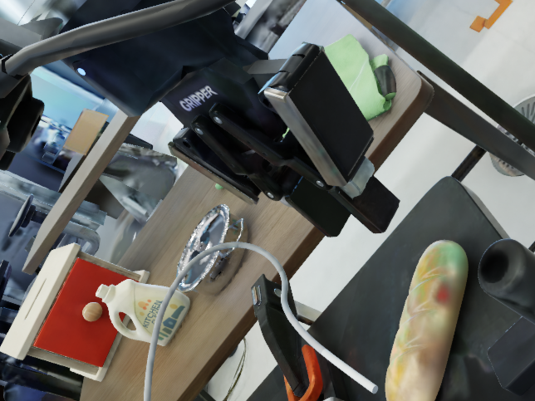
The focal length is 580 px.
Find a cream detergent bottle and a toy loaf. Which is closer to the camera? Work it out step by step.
Cream detergent bottle: pixel (140, 311), depth ≈ 62.2 cm
Toy loaf: pixel (414, 388), depth ≈ 30.4 cm
Comparison: 30.4 < 62.2
Closer to the camera: toy loaf
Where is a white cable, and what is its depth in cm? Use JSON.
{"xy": [147, 400], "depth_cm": 29.3}
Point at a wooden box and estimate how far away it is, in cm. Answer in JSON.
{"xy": [70, 276], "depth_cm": 75.2}
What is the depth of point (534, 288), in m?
0.246
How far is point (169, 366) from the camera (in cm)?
61.3
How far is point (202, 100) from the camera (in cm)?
27.7
